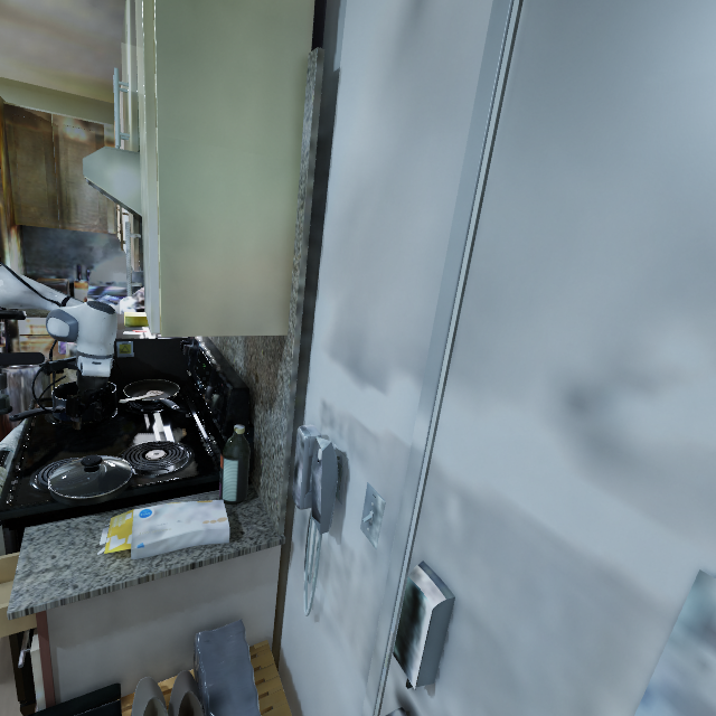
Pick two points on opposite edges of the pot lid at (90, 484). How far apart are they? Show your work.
Actual size ≈ 13.7 cm
Opposite edges: (90, 455), (90, 504)
Size in pixels = 504 - 455 = 49 px
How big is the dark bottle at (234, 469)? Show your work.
Actual size ≈ 22.9 cm
Opposite edges: (233, 504), (236, 432)
Size in pixels = √((236 - 233)² + (504 - 432)²) = 72 px
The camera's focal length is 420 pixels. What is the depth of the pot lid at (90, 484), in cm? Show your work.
Distance from the camera = focal length × actual size / size in pixels = 420 × 13.7 / 49 = 117.4 cm
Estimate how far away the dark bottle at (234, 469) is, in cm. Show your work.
Distance from the camera = focal length × actual size / size in pixels = 420 × 22.9 / 72 = 133.6 cm
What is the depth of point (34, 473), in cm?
124.3
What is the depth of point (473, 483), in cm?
60.1
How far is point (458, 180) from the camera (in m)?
0.610
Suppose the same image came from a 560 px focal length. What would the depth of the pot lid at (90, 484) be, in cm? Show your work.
Distance from the camera = focal length × actual size / size in pixels = 560 × 13.7 / 49 = 156.6 cm
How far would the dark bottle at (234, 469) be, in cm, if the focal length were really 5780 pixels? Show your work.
Distance from the camera = focal length × actual size / size in pixels = 5780 × 22.9 / 72 = 1838.4 cm
